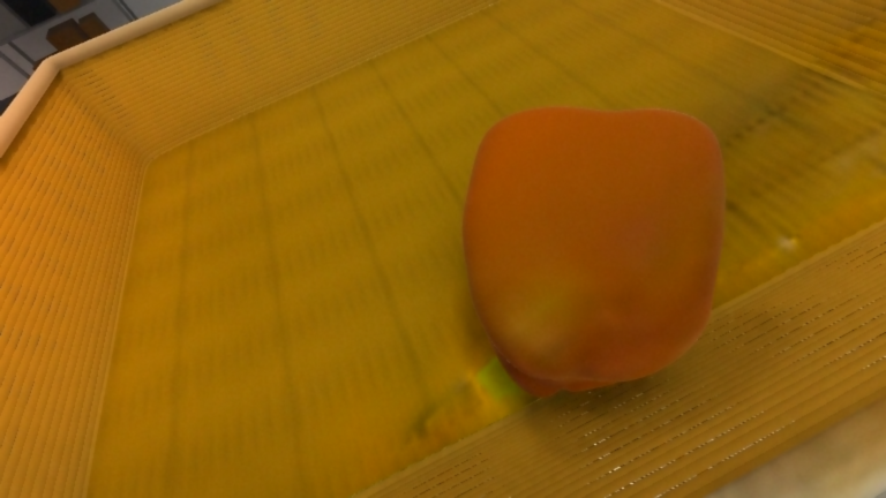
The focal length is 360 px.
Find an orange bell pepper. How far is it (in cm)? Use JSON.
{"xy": [590, 268], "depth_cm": 7.3}
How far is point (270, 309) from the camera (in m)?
0.157
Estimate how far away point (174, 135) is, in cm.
25.4
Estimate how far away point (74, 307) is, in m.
0.162
